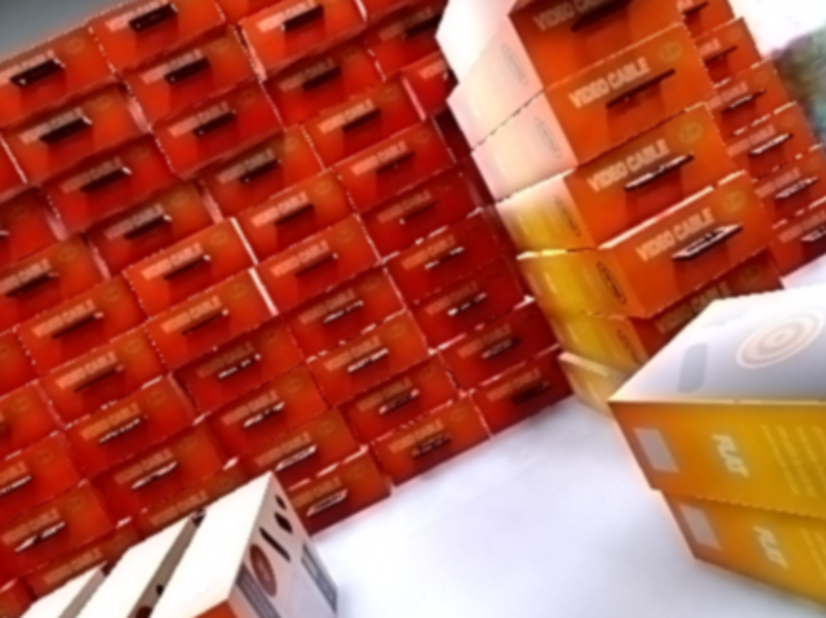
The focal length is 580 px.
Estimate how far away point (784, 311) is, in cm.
25.4
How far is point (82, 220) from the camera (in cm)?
48.2
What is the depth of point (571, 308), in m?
0.421
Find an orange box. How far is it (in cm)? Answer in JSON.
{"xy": [807, 384], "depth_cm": 19.4}
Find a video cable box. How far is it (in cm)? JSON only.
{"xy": [676, 267], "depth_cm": 33.3}
